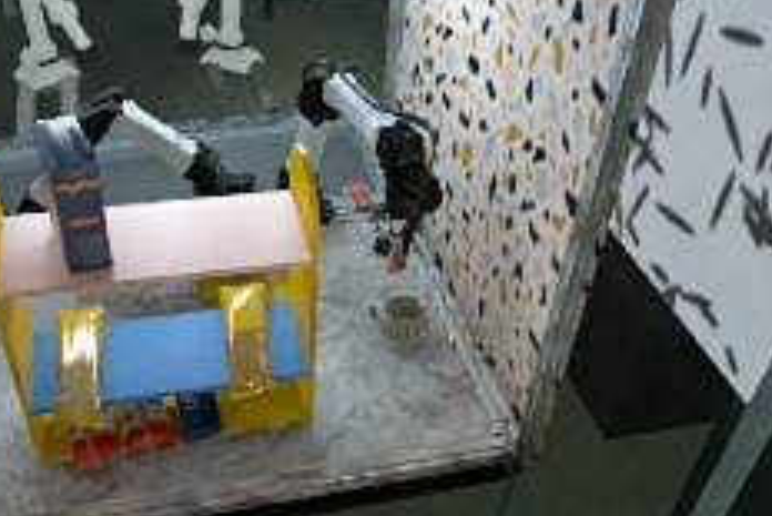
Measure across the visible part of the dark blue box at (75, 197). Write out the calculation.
Physical size ≈ 23.4 cm
Edge pixels: (59, 120), (91, 272)
Size in pixels = √((91 − 59)² + (272 − 120)²) = 155 px
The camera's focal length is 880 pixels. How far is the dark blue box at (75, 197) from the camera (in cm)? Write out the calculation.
Distance from the camera = focal length × physical size ÷ size in pixels = 880 × 23.4 ÷ 155 = 132.9 cm
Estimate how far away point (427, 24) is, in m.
1.993
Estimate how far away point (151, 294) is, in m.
1.946
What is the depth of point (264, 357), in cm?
158.1
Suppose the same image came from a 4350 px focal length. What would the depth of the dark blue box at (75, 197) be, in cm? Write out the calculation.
Distance from the camera = focal length × physical size ÷ size in pixels = 4350 × 23.4 ÷ 155 = 656.7 cm
